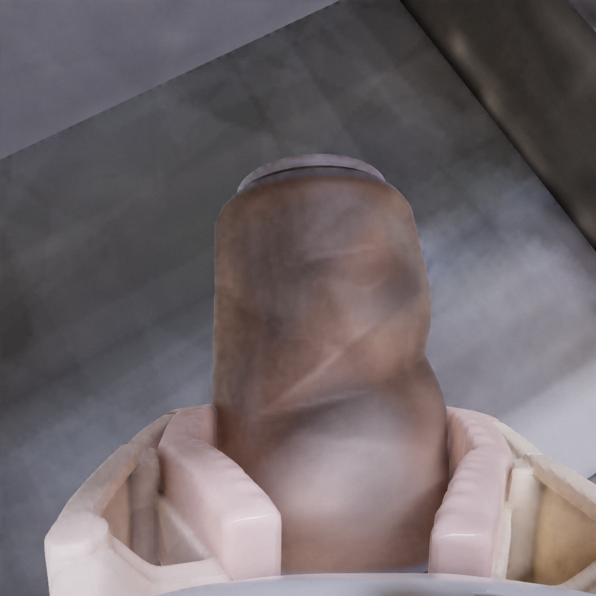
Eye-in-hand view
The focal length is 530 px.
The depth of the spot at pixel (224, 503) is 0.086 meters.
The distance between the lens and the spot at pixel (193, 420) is 0.128 meters.
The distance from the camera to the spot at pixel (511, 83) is 0.369 meters.
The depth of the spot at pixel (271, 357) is 0.146 meters.
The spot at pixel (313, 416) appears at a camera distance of 0.134 meters.
